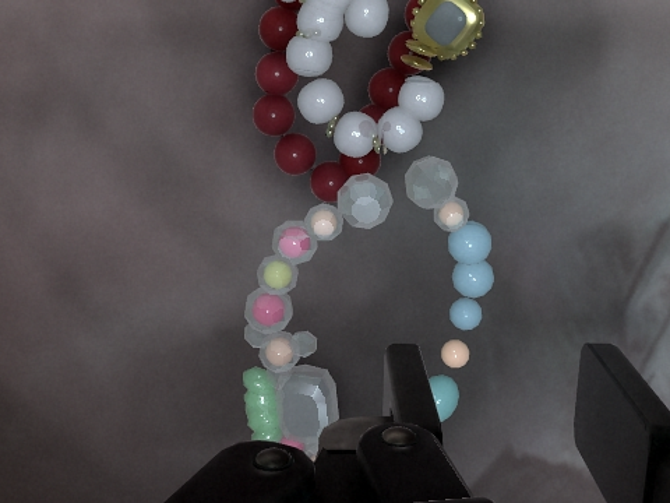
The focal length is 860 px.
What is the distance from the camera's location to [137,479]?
0.24 metres

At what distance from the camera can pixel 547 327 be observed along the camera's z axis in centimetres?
22.5

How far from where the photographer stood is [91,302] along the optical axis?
0.22m

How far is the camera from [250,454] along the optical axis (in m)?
0.12

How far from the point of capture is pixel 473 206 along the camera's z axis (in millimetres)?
216

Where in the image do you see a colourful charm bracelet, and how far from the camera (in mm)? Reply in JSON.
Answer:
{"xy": [288, 408], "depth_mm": 219}

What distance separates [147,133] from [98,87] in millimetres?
16

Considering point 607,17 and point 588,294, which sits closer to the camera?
point 607,17

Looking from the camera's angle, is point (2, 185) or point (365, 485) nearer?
point (365, 485)

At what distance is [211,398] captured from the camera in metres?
0.23

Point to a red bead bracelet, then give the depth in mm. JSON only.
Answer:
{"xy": [284, 17], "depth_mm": 194}

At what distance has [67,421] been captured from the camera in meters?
0.23

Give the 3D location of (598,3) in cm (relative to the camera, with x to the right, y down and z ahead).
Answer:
(6.2, -5.8, 20.1)

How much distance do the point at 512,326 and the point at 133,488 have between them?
0.11 meters

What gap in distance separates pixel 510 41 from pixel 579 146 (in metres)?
0.03

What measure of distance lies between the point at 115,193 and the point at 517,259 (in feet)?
0.34

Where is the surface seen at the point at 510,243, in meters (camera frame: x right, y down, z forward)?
(0.045, -0.002, 0.219)

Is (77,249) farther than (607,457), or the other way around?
(77,249)

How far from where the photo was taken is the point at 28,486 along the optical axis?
23.8cm

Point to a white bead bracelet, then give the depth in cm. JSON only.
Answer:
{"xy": [397, 120], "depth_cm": 19.1}
